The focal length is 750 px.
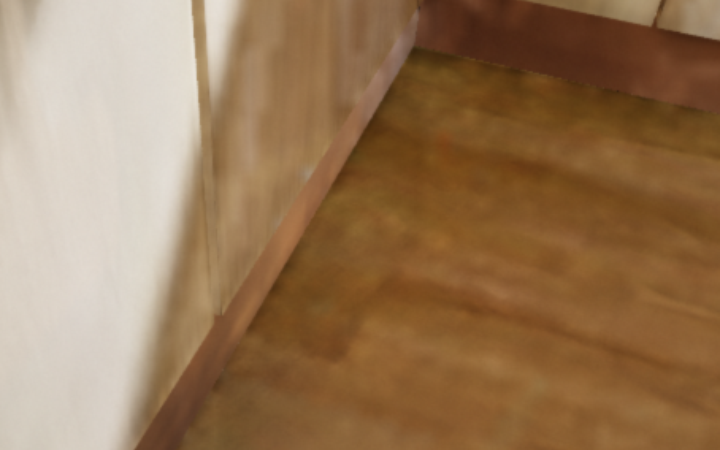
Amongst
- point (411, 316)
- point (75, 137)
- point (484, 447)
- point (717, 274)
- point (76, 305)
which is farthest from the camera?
point (717, 274)

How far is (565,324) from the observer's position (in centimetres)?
53.4

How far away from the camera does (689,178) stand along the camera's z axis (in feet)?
2.258

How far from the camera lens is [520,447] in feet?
1.484

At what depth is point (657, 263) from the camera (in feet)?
1.944

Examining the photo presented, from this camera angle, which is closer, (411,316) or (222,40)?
(222,40)

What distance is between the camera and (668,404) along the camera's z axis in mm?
487

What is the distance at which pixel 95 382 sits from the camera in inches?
10.97

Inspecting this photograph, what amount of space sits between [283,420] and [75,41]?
295 mm

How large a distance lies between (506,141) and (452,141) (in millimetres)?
53

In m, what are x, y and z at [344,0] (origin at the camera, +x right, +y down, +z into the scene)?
(-0.009, -0.139, 0.462)

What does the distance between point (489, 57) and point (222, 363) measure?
19.68 inches

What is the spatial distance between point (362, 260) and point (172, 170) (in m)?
0.285

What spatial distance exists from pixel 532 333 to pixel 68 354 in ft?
1.145

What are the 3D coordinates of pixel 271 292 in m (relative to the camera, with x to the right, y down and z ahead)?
(-0.063, 0.048, 0.532)

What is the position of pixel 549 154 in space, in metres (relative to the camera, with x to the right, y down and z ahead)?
(0.177, -0.066, 0.698)

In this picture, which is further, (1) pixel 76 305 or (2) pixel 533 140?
(2) pixel 533 140

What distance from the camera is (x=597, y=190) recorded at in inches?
26.00

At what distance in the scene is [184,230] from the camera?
0.322 metres

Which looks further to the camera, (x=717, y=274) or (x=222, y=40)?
(x=717, y=274)

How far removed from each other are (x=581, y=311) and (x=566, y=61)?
1.161 ft

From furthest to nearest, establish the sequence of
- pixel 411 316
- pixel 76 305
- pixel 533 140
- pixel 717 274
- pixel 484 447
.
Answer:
1. pixel 533 140
2. pixel 717 274
3. pixel 411 316
4. pixel 484 447
5. pixel 76 305

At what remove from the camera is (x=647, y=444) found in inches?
18.20
